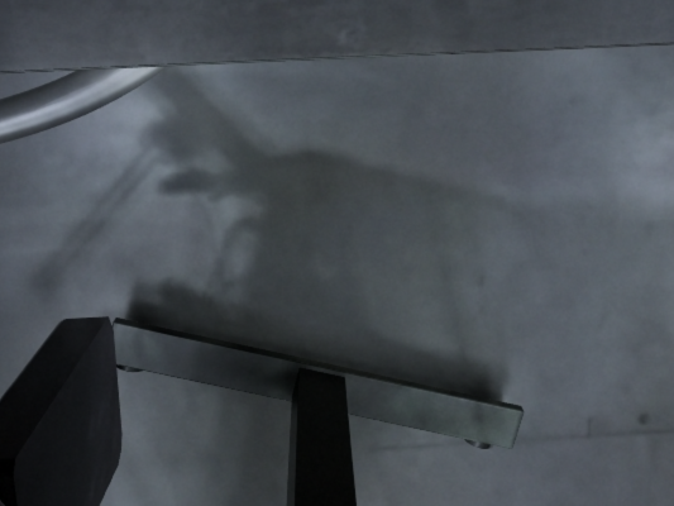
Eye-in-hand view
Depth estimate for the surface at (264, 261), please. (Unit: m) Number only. 1.33
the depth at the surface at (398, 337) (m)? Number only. 1.36
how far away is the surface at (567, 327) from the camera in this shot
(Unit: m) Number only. 1.37
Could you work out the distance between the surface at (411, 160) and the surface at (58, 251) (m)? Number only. 0.51
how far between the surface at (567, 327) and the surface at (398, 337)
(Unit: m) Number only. 0.25
